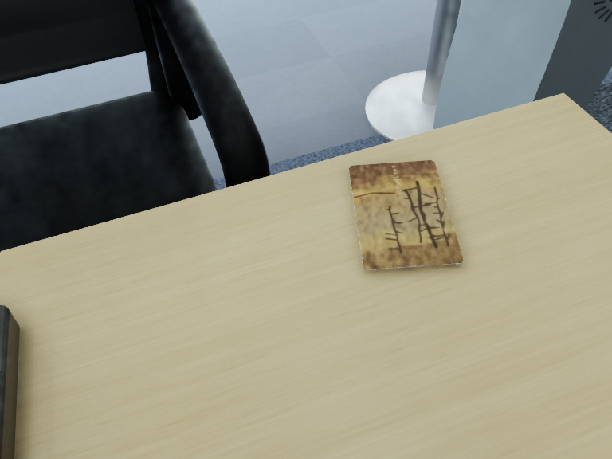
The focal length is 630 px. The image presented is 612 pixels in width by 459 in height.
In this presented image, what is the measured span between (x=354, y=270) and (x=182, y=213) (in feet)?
0.364

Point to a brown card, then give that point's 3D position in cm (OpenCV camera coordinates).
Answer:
(408, 198), at (6.1, -1.9, 37.4)

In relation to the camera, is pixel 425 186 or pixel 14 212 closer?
pixel 425 186

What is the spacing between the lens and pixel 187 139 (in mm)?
827

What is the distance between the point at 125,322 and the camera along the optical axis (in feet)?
1.065

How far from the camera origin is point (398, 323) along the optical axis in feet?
1.037

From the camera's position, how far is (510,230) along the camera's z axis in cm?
35.6

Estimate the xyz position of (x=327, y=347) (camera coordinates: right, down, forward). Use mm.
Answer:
(11, 58, 308)

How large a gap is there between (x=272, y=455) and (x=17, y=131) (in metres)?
0.726

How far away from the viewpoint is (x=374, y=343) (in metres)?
0.309

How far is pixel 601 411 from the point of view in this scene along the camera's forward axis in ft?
0.913

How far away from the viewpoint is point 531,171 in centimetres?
38.9

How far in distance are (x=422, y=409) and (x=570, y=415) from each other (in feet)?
0.210

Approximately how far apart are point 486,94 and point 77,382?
3.345 ft

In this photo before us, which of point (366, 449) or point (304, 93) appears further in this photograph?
point (304, 93)

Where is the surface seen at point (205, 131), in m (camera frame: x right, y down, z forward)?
(-0.258, -0.250, 1.621)

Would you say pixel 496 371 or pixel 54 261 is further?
pixel 54 261

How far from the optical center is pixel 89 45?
2.814ft
